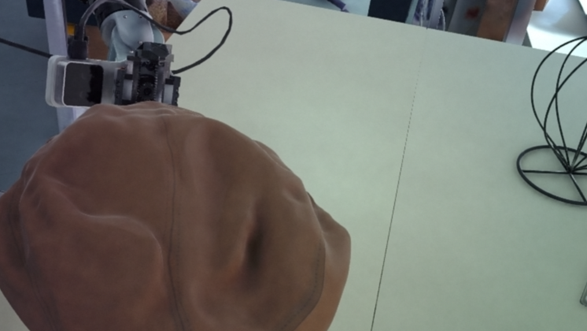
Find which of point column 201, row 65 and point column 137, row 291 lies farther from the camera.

point column 201, row 65

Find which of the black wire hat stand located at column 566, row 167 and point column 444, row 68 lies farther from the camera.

point column 444, row 68

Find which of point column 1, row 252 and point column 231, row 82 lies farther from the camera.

point column 231, row 82

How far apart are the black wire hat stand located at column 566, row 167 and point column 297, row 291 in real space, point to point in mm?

649 mm

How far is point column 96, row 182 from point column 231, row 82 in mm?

640 mm

